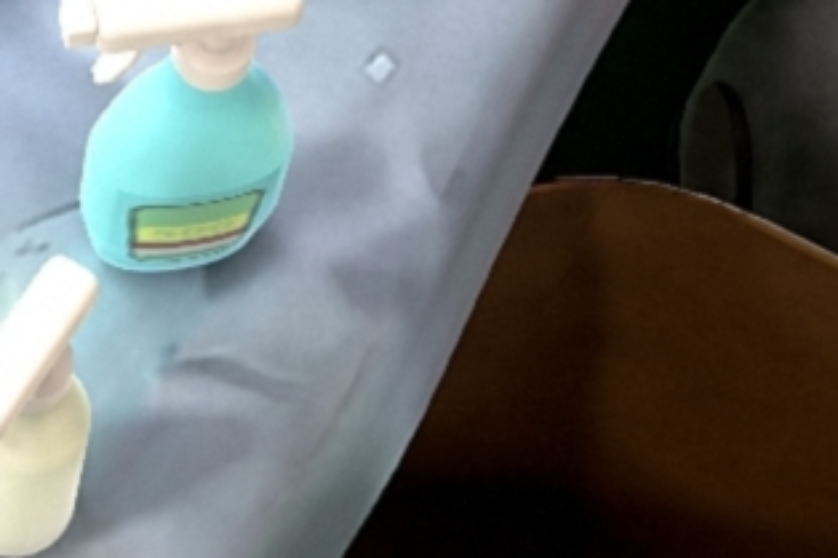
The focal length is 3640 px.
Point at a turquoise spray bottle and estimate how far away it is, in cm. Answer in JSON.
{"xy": [182, 174], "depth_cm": 143.1}
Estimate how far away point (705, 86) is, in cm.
218.9
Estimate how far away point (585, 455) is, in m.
2.129
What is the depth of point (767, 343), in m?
1.862
